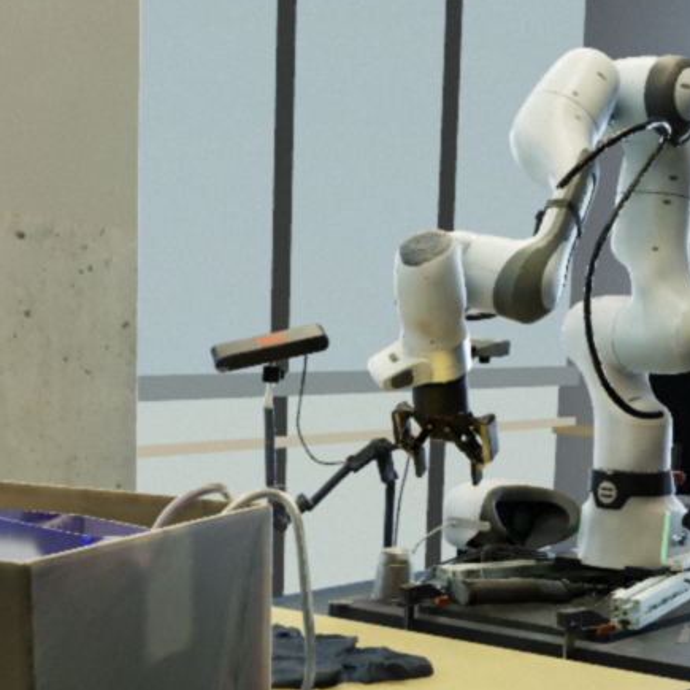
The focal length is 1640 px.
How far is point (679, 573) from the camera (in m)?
2.374
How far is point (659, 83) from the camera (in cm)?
218.6
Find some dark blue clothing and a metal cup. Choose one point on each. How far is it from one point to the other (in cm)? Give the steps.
Dark blue clothing: pixel (356, 668), depth ≈ 187.7 cm
Metal cup: pixel (395, 559), depth ≈ 237.5 cm
Offset across the image ≈ 15.4 cm
Depth offset = 237.5 - 187.7 = 49.8 cm
Straight-line distance = sqrt(offset across the image^2 + depth offset^2) = sqrt(15.4^2 + 49.8^2) = 52.1 cm
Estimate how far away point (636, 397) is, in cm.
236.7
